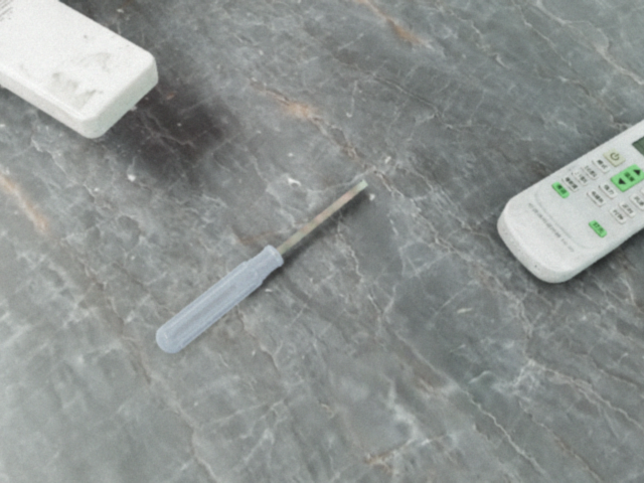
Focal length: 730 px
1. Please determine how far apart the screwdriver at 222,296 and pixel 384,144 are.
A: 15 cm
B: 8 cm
A
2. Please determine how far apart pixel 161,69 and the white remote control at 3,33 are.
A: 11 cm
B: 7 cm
A
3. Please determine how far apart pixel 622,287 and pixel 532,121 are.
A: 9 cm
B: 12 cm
B
